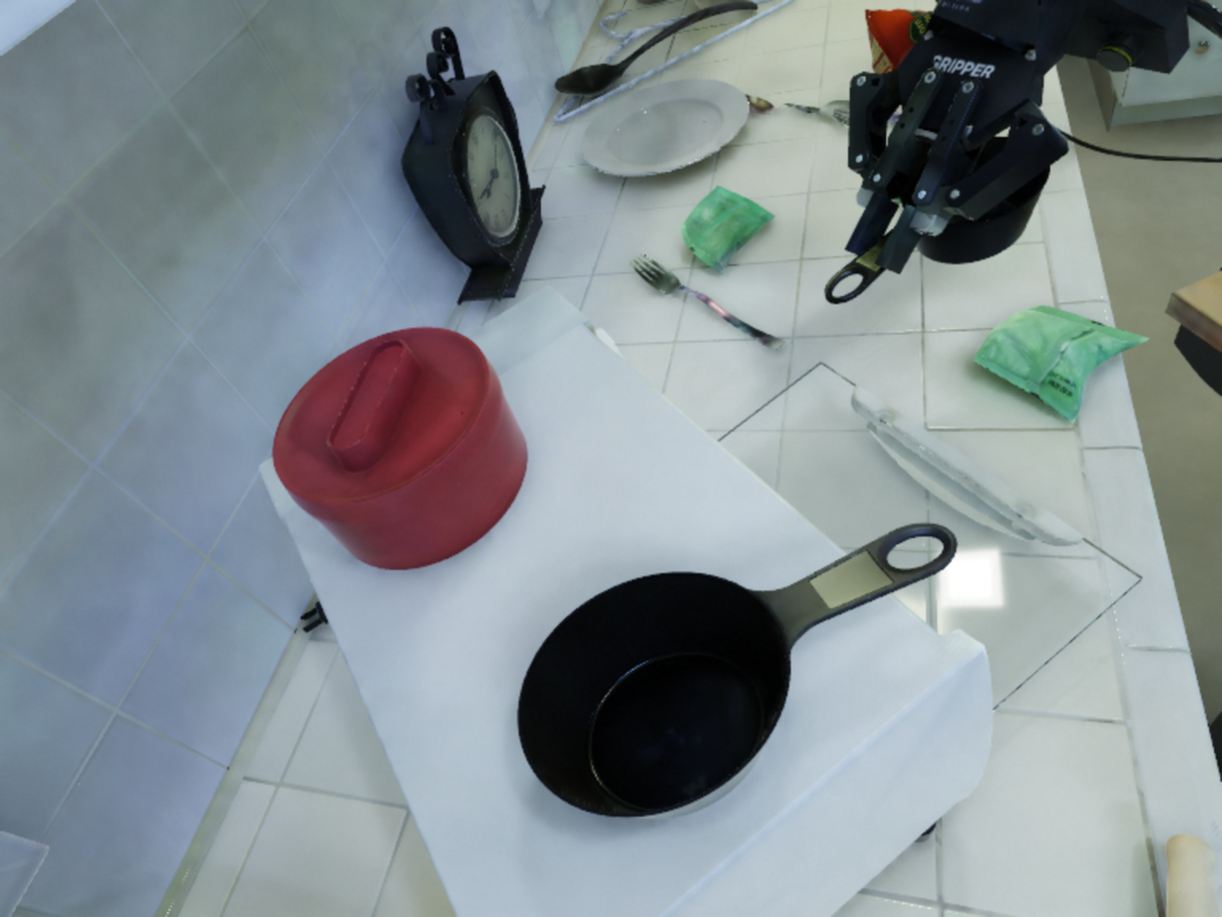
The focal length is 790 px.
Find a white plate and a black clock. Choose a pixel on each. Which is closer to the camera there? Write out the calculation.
White plate: pixel (699, 131), depth ≈ 97.1 cm
Black clock: pixel (457, 179), depth ≈ 76.8 cm
Comparison: 76.8 < 97.1
Closer: black clock
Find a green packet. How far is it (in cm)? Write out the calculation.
Location: (740, 215)
Opposite edges: (698, 202), (744, 244)
Size in the image = sqrt((744 - 698)^2 + (244 - 202)^2) = 62 px
True size ≈ 6.5 cm
Depth = focal length * true size / size in the image = 790 * 6.5 / 62 = 82.8 cm
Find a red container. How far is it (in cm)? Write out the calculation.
Location: (389, 441)
Opposite edges: (309, 514), (500, 386)
Size in the image = sqrt((500 - 309)^2 + (514 - 386)^2) = 230 px
True size ≈ 11.0 cm
Depth = focal length * true size / size in the image = 790 * 11.0 / 230 = 37.8 cm
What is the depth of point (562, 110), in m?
1.106
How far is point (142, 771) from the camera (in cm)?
51.6
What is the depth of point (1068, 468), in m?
0.566
